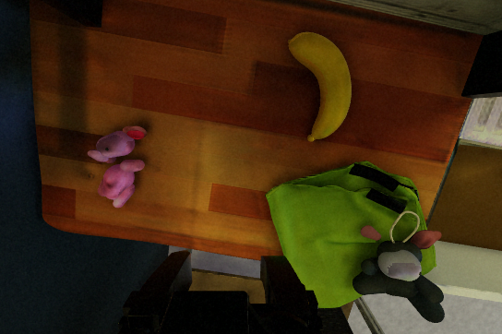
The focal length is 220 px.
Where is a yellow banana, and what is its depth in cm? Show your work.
Location: (334, 67)
Opposite edges: (313, 32), (333, 131)
Size in pixels = √((333 - 313)² + (131 - 32)²) = 101 px
Real size ≈ 7.9 cm
Depth = focal length × real size / size in pixels = 220 × 7.9 / 101 = 17.2 cm
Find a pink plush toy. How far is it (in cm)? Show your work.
Location: (119, 185)
Opposite edges: (111, 199), (129, 159)
Size in pixels = √((129 - 111)² + (199 - 159)²) = 44 px
Real size ≈ 3.9 cm
Depth = focal length × real size / size in pixels = 220 × 3.9 / 44 = 19.5 cm
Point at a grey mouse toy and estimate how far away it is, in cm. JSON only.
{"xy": [393, 264], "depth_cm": 18.2}
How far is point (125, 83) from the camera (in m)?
0.195
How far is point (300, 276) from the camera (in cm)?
21.8
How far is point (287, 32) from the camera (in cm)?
18.6
